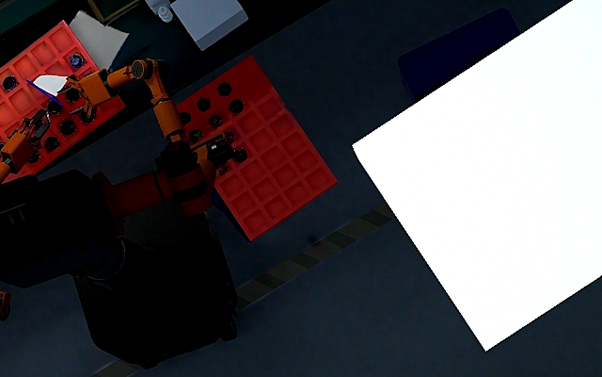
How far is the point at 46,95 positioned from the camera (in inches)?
167.81

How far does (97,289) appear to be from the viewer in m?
4.559

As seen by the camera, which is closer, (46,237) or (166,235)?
(46,237)

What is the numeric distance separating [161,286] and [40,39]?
0.839m

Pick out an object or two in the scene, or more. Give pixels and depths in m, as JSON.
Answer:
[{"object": "red tray", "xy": [276, 188], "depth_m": 4.413}]

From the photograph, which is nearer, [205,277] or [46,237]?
[46,237]

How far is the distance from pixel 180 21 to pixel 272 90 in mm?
387

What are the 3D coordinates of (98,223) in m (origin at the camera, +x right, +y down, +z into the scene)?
(-0.486, 0.085, 3.418)

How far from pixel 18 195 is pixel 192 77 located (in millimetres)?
1126

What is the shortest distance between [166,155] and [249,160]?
1056 millimetres

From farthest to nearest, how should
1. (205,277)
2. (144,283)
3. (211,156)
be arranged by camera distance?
(205,277), (144,283), (211,156)

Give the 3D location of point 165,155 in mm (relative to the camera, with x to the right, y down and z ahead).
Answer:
(-324, -77, 3398)

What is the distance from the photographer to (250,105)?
4.469 meters

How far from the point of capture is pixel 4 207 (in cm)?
322.7

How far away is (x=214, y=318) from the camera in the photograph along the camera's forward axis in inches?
176.97

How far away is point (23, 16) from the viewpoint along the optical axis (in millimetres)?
4000

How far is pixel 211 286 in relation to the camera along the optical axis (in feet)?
14.808

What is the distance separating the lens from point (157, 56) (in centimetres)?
426.5
